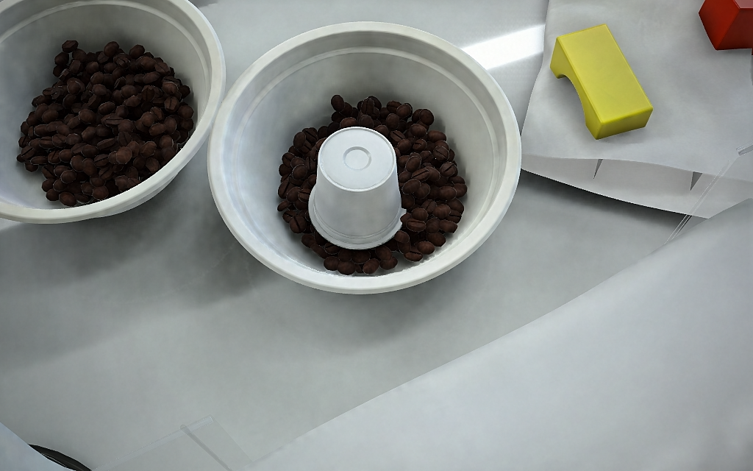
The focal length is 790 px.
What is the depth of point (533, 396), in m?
0.225
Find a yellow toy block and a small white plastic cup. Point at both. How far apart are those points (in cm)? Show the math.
Yellow toy block: at (612, 73), depth ≈ 42.1 cm
Small white plastic cup: at (344, 208), depth ≈ 37.9 cm
Difference across the image ≈ 15.8 cm
Depth difference = 42.1 - 37.9 = 4.2 cm
Straight-line distance = sqrt(difference across the image^2 + depth difference^2) = sqrt(15.8^2 + 4.2^2) = 16.3 cm
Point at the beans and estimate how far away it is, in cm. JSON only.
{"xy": [84, 63], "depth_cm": 45.9}
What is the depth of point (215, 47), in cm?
41.8
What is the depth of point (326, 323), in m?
0.409
